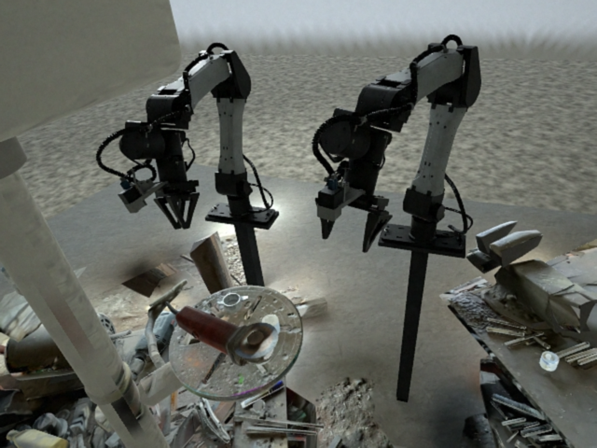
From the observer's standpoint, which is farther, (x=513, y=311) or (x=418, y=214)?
(x=513, y=311)

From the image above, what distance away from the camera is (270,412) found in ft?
3.688

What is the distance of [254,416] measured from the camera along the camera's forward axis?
111.1 cm

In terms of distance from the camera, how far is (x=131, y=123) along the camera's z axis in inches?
28.67

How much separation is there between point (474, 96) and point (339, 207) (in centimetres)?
42.5

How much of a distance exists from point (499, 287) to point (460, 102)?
537 millimetres

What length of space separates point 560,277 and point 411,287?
1.141 feet

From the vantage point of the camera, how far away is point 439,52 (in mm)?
734

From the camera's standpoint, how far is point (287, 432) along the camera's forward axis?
1072 mm

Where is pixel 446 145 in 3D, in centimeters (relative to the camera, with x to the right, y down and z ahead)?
(31.8, -17.0, 83.6)

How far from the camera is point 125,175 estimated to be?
0.762 meters

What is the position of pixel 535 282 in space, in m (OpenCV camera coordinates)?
(0.566, 0.139, 0.925)

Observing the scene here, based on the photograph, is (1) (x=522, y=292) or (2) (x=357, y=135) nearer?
(2) (x=357, y=135)

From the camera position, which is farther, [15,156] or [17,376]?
[17,376]

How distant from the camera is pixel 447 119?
0.809 meters

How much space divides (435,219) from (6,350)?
47.12 inches

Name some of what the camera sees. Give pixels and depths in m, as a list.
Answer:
- grey metal ring fitting (231,299): 0.882 m
- red angle grinder (255,346): 0.693 m
- grey angular clamp (546,300): 0.909 m

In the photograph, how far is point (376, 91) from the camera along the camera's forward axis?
63.9cm
